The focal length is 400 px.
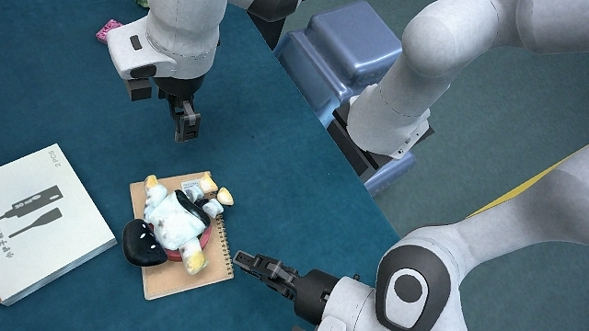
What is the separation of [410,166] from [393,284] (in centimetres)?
111.2

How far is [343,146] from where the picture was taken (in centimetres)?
94.2

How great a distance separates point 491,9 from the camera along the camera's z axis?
23.57 inches

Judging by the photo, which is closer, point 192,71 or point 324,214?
point 192,71

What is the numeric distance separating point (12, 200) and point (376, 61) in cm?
83.2

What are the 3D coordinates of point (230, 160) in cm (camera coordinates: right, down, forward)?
(-13.1, -1.0, 80.9)

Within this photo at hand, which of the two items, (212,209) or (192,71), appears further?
(212,209)

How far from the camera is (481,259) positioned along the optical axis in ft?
1.783

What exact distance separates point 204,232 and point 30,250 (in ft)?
0.857

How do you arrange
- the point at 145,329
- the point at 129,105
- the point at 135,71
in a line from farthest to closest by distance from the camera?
1. the point at 129,105
2. the point at 145,329
3. the point at 135,71

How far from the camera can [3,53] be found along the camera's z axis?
775 mm

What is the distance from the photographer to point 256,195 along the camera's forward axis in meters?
0.791

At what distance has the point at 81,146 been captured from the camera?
29.02 inches

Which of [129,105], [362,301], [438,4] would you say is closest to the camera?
[362,301]

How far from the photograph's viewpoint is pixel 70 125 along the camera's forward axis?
74.9cm

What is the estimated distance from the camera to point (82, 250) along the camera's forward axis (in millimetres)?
625

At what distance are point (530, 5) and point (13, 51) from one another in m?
0.906

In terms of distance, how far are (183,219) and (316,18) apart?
0.660 meters

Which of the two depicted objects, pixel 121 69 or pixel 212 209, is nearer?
pixel 121 69

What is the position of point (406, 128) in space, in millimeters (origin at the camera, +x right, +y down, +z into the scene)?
(235, -78, 833)

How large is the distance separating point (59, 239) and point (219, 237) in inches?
10.05

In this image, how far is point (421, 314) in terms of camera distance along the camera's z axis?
17.86 inches

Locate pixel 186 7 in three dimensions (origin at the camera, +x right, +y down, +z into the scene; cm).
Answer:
(-11.3, -16.5, 41.4)
